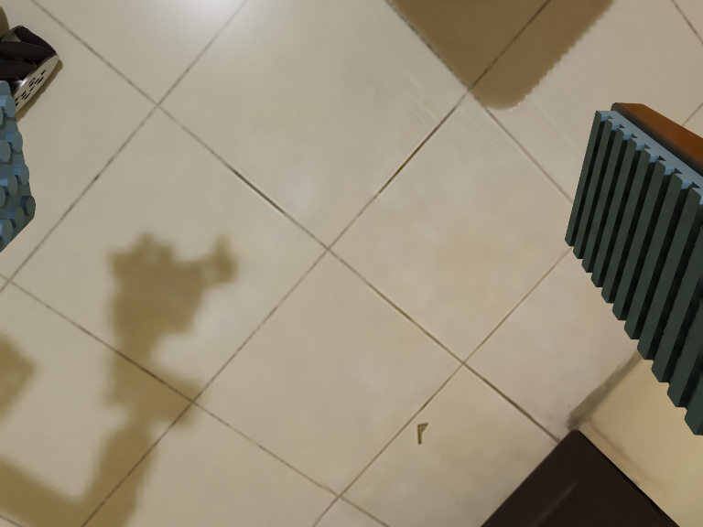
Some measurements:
Looking through the camera, point <379, 319> is about 1.3 m away.
From the viewpoint of this photo, point <444, 240> is 1.3 m away.
The camera sees point <428, 373> at a depth of 1.4 m.
Comparing point <622, 336> and point <192, 241>, the more distant object is point <622, 336>.
From the lens, point <169, 522> is about 1.3 m away.
Point <413, 524> sits 1.5 m from the camera.
